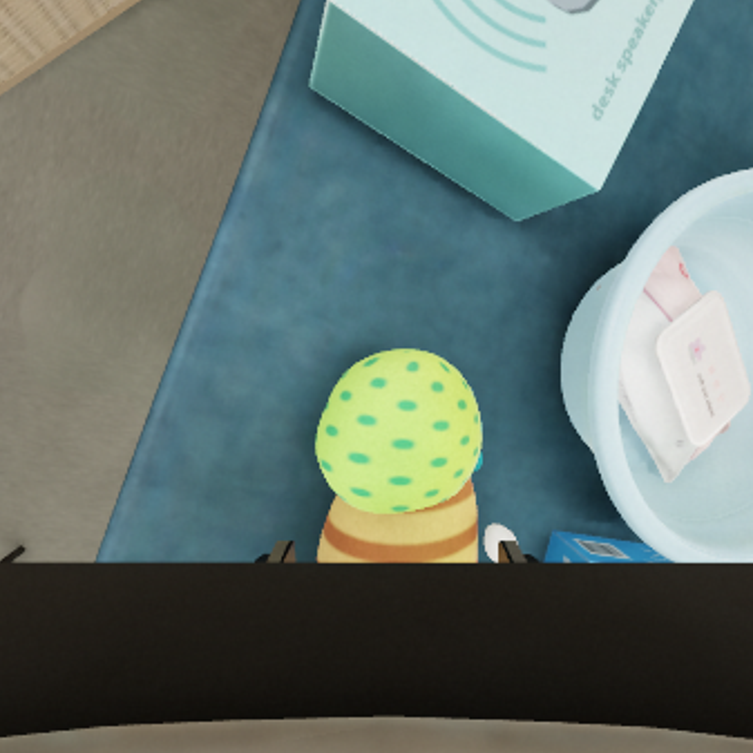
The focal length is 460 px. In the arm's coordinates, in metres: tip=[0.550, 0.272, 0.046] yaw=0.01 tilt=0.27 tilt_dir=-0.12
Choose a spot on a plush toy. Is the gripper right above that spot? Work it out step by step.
Plush toy: at (367, 432)
Where the gripper would land: (374, 506)
Offset right in the picture ≈ -0.004 m
Offset up in the picture ≈ 0.042 m
Picture right, in the arm's axes = (cos(yaw), sin(yaw)) = (cos(0.01), sin(0.01)) = (1.000, 0.010)
Picture up, in the arm's axes = (-sin(yaw), cos(yaw)) = (-0.010, 1.000)
Move = offset right × picture right + offset up × picture up = -0.004 × (1.000, 0.010) + 0.042 × (-0.010, 1.000) = (-0.004, 0.042) m
New position = tip + move = (0.550, 0.272) + (-0.004, 0.042) = (0.546, 0.314) m
Distance to move = √((-0.004)² + 0.042²) = 0.042 m
Lined up (within 0.02 m)? 0.042 ≥ 0.02, so no
